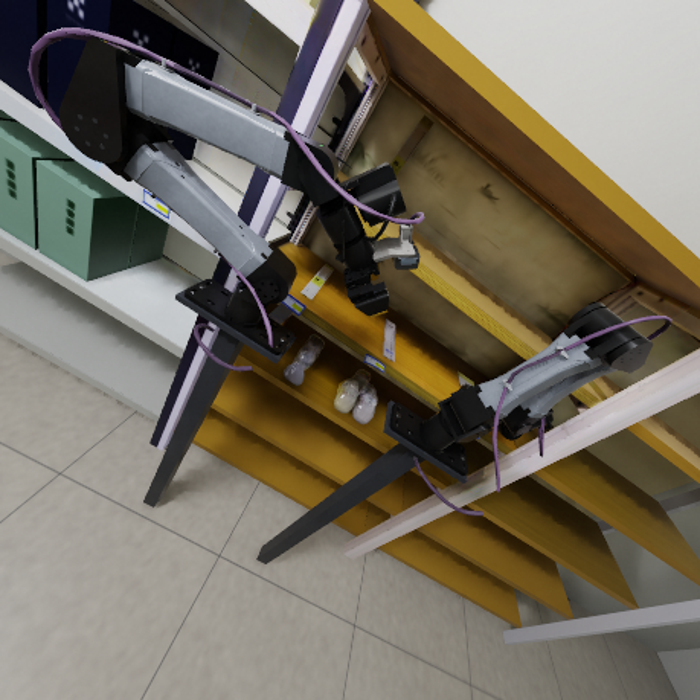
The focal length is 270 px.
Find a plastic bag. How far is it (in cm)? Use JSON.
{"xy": [363, 407], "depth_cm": 89.0}
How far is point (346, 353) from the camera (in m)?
1.118
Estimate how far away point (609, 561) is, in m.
1.150
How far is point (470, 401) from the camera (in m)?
0.521
